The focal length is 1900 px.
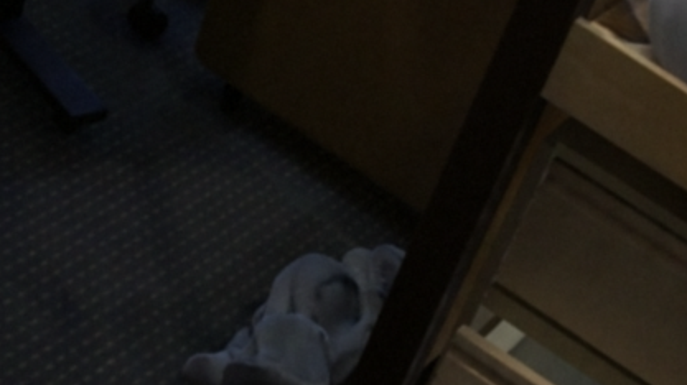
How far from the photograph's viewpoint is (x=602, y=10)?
2277mm

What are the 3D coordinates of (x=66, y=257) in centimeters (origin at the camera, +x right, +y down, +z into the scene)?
(-42.9, 10.1, 297.7)

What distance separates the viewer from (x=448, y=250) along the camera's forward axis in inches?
90.02

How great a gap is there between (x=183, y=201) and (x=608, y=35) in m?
1.24

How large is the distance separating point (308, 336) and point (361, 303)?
0.664 feet

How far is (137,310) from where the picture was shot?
9.620 feet

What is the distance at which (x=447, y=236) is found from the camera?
89.73 inches

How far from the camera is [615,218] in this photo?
224.2 centimetres

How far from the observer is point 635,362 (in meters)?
2.30

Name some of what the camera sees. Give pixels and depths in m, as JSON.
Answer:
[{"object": "grey cloth", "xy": [287, 341], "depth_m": 2.806}]

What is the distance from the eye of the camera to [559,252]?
90.27 inches

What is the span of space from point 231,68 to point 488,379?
3.626 ft

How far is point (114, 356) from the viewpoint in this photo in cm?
283.9

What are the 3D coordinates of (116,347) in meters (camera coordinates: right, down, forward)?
(-0.339, 0.233, 2.854)
